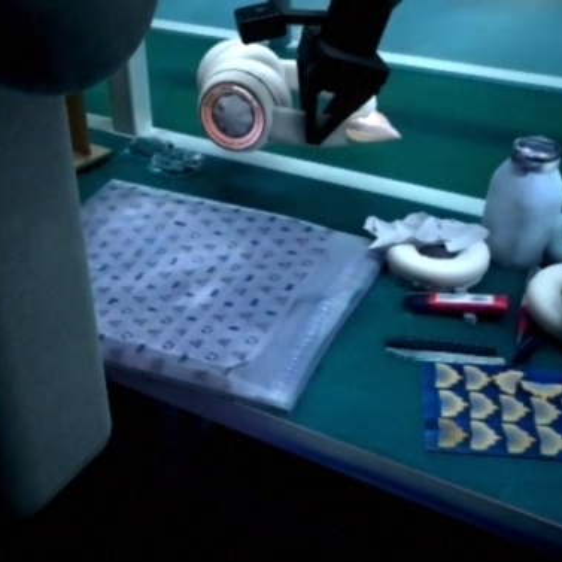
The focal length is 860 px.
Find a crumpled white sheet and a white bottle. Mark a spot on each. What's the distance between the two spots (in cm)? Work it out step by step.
Crumpled white sheet: pixel (413, 234), depth ≈ 80.8 cm
White bottle: pixel (518, 206), depth ≈ 77.4 cm
Difference in the image plane ≈ 9.0 cm
Depth difference = 80.8 - 77.4 = 3.4 cm
Straight-line distance = √(difference in the image plane² + depth difference²) = √(9.0² + 3.4²) = 9.6 cm
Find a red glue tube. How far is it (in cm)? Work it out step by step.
Position in the image: (470, 301)
Edges: (426, 301), (506, 305)
Apparent size = √((506 - 426)² + (305 - 301)²) = 80 px
Physical size ≈ 6.7 cm
Distance from the camera = focal length · physical size / apparent size = 860 · 6.7 / 80 = 72.0 cm
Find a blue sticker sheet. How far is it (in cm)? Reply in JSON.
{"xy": [547, 410], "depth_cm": 64.1}
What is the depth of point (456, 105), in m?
1.177
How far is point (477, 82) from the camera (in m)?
1.246
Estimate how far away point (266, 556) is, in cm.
146.8
